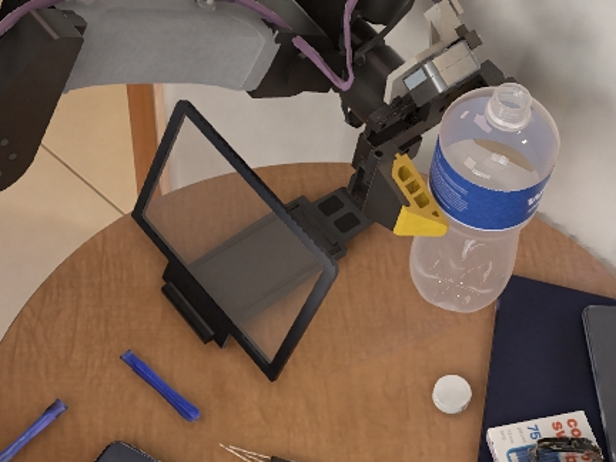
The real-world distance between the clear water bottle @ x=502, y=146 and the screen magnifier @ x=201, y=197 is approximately 249 millimetres.
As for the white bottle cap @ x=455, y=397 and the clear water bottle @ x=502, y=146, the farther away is the white bottle cap.
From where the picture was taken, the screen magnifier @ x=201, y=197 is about 909 millimetres away.
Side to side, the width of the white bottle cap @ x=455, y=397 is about 31 millimetres.
